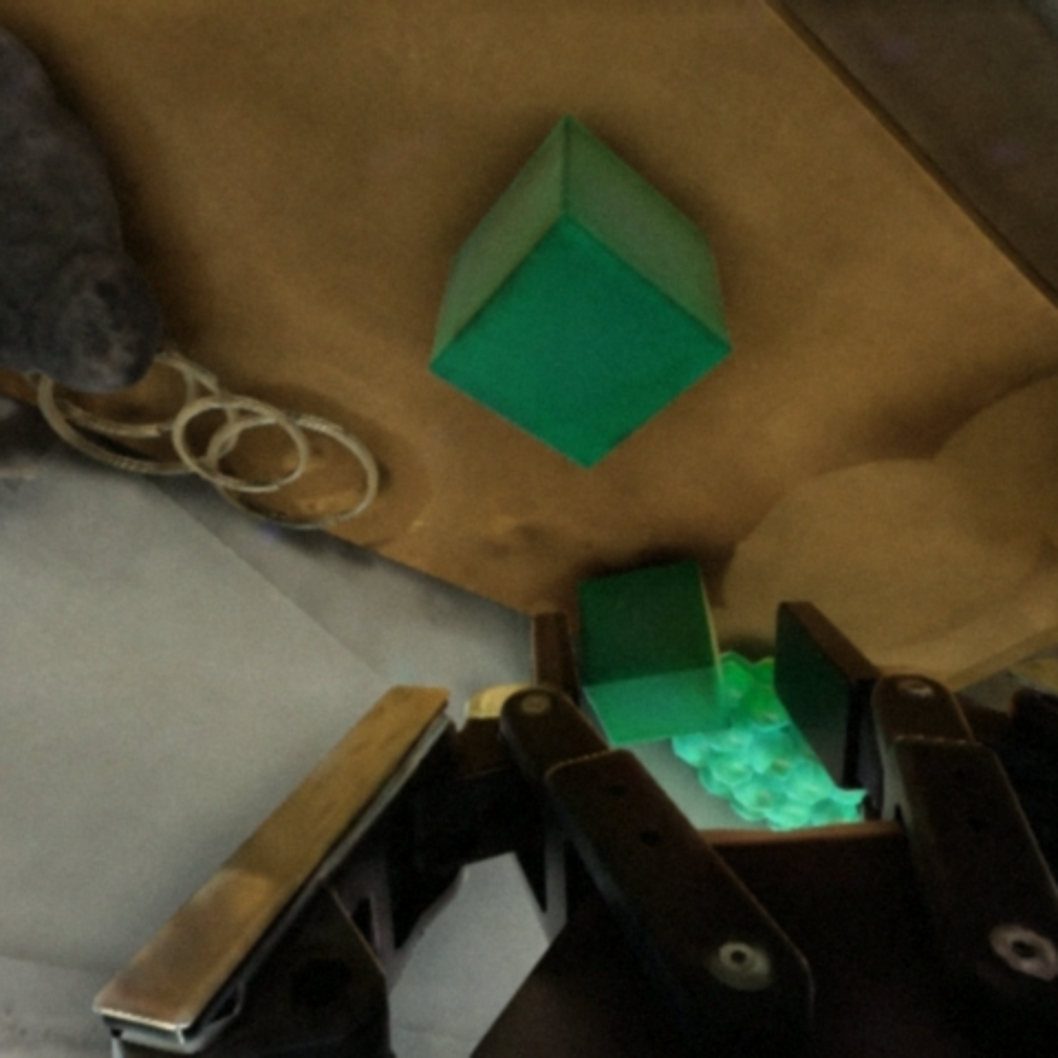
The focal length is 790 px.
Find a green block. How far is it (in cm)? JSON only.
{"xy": [624, 679], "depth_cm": 16.8}
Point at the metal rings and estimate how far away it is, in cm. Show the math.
Location: (294, 419)
Edges: (172, 436), (376, 492)
Size in the image = √((376 - 172)² + (492 - 436)²) = 212 px
Real size ≈ 4.0 cm
Depth = focal length × real size / size in the image = 790 × 4.0 / 212 = 14.9 cm
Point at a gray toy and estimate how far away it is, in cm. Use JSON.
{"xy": [12, 197], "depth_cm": 10.1}
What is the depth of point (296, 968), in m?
0.07
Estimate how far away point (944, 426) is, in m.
0.15
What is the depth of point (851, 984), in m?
0.07
